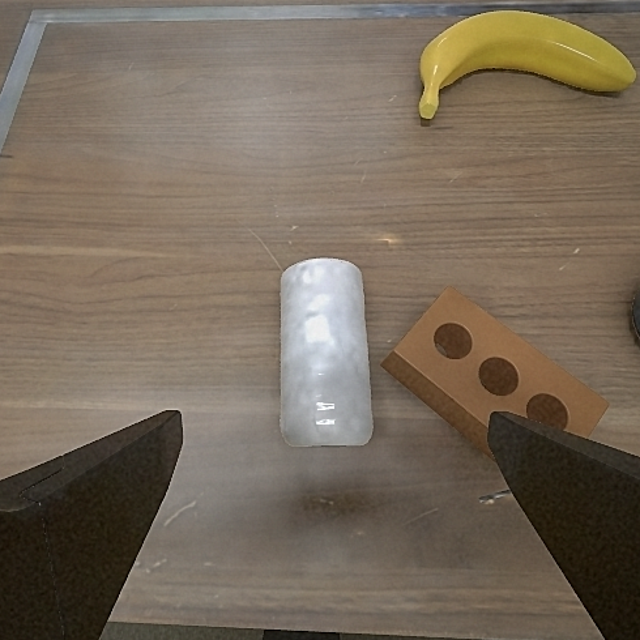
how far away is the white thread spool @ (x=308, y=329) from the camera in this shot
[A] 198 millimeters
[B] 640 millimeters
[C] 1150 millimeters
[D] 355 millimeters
[A]

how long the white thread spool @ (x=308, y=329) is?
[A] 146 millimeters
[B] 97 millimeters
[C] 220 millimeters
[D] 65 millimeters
[B]

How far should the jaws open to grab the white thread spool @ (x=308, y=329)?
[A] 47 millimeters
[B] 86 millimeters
[A]

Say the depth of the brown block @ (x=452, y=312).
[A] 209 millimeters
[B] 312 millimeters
[A]

